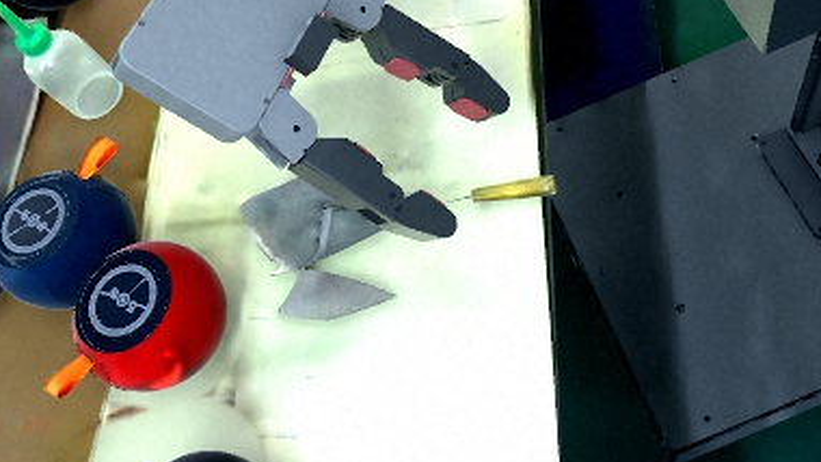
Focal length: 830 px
line length the yellow handled awl at 515,188 to the blue round speaker at 61,229: 409 mm
true width of the red round speaker at 119,335: 123 mm
the yellow handled awl z distance from camera: 770 mm
